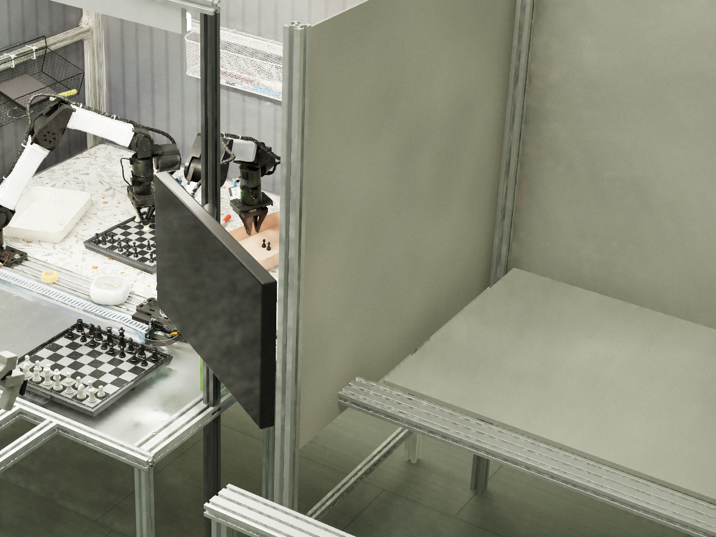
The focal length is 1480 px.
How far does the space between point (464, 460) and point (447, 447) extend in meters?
0.081

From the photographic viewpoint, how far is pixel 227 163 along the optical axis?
3.697m

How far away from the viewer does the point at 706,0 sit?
3487mm

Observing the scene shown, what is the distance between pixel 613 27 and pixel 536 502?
1.478 m

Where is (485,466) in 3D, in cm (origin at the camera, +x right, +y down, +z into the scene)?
(37.4, 58.3, 434.6)

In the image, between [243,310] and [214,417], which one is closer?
[243,310]

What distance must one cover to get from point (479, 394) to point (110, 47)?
70.78 inches

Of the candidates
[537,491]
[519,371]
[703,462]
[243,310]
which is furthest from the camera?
[537,491]

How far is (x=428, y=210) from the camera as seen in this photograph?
3.599 m

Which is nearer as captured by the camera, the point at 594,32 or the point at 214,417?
the point at 214,417

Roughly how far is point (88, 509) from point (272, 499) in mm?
749

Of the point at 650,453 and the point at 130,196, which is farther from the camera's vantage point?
the point at 130,196

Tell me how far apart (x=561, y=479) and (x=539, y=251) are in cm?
94.4

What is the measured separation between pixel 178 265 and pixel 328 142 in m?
0.433

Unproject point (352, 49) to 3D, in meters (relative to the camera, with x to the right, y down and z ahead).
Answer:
(-0.012, -0.452, 3.052)

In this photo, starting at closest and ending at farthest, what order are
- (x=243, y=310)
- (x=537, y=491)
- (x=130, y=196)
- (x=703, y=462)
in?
1. (x=243, y=310)
2. (x=703, y=462)
3. (x=130, y=196)
4. (x=537, y=491)

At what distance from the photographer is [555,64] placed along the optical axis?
12.339 feet

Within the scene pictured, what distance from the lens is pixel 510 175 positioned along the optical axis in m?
3.906

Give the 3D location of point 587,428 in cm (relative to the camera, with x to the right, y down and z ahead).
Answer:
(52.0, 36.4, 335.5)

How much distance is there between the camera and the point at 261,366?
102.25 inches

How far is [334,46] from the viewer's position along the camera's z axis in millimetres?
2988

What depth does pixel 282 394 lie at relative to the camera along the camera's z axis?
125.35 inches

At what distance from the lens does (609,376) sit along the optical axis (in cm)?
355.7
